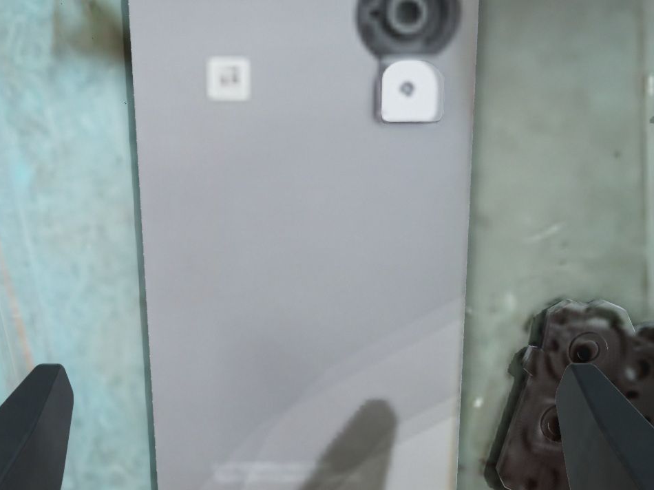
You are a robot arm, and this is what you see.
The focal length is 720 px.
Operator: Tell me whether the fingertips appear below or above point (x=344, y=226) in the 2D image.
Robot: Below.
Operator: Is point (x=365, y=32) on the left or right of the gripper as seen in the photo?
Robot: Right.
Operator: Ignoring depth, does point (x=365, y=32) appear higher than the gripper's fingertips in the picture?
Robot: Yes.
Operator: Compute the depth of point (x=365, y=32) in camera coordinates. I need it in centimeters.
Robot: Around 15.1 cm.
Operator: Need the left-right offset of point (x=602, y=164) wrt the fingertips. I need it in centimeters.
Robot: 6.4 cm right.
